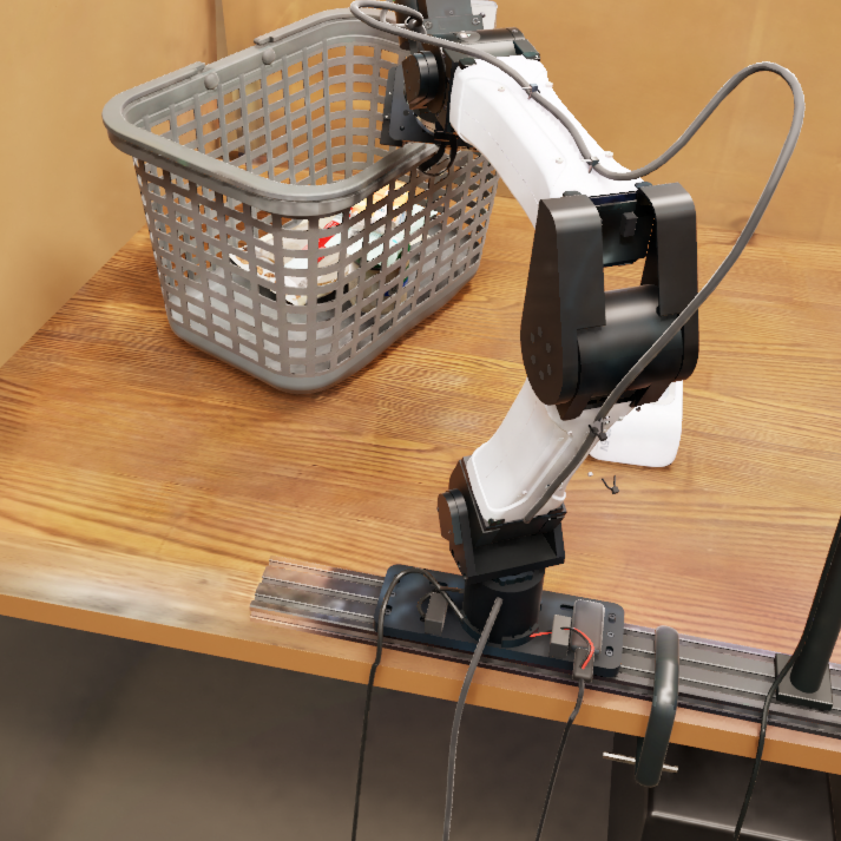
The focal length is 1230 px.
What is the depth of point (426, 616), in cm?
97.9
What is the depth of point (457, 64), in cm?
84.9
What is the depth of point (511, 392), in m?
1.315
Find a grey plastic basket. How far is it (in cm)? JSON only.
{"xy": [324, 357], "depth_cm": 124.0}
